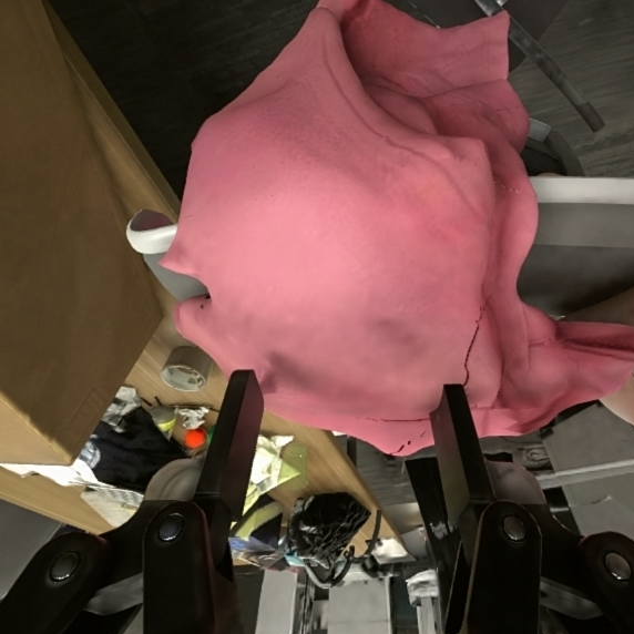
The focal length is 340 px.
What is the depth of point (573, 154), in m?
0.542
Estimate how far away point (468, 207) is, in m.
0.095
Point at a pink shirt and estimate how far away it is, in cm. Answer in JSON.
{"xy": [401, 297], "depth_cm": 9.8}
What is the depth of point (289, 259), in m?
0.104
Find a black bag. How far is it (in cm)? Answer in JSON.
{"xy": [326, 531], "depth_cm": 103.2}
